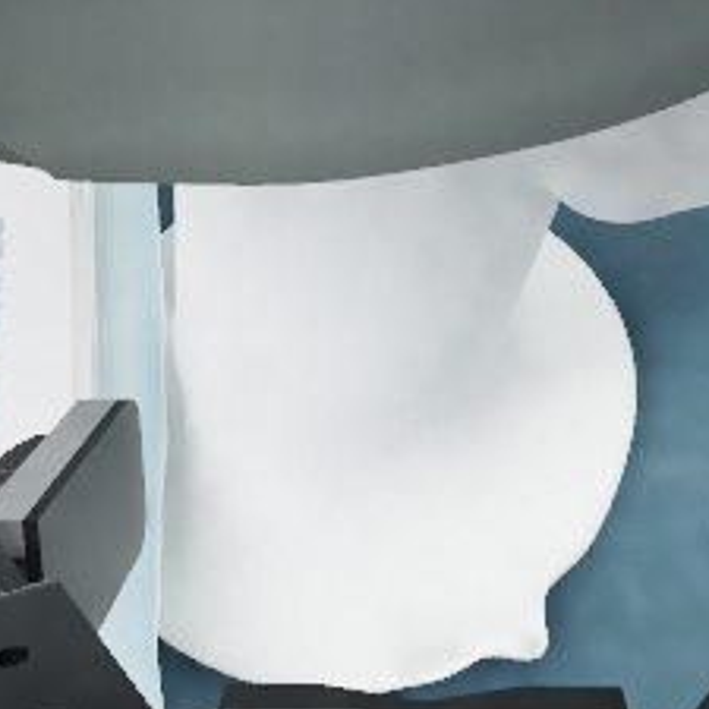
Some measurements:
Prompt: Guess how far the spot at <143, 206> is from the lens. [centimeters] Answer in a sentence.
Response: I'd say 25.5 centimeters.

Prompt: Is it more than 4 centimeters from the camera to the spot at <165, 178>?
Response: yes

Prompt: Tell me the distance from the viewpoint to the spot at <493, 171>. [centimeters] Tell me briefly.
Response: 15.7 centimeters or so.

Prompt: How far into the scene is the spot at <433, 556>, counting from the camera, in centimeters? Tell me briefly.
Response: Depth: 23.7 centimeters.

